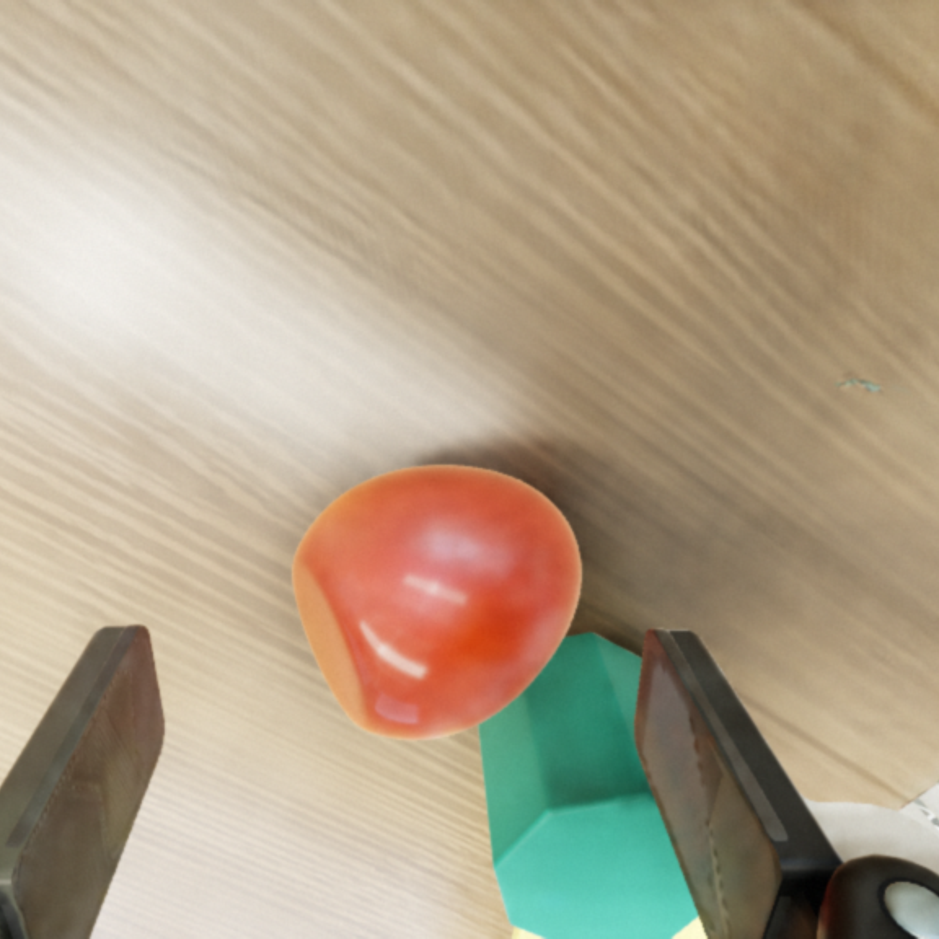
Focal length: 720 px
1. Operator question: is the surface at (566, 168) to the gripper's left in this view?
No
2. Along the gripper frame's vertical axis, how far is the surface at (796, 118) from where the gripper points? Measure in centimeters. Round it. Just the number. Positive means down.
-7
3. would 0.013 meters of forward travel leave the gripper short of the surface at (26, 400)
Yes
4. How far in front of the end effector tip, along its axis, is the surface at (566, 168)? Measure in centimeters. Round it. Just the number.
3
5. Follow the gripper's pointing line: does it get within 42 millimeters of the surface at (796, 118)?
No
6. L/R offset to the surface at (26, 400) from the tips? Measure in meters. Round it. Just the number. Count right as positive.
-0.07
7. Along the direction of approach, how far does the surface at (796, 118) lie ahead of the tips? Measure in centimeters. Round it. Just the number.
3
